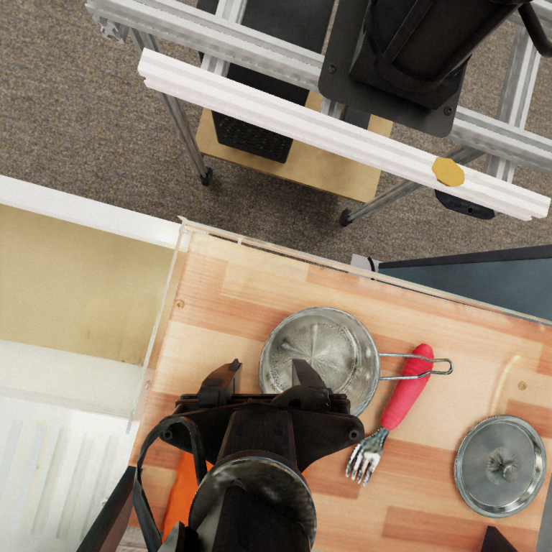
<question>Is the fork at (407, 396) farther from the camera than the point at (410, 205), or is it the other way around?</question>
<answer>the point at (410, 205)</answer>
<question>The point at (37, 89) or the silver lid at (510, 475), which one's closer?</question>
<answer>the silver lid at (510, 475)</answer>
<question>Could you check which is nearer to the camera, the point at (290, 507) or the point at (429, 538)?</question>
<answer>the point at (290, 507)</answer>
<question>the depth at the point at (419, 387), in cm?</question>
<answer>21.1 centimeters</answer>
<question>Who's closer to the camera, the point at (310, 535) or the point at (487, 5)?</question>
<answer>the point at (310, 535)</answer>
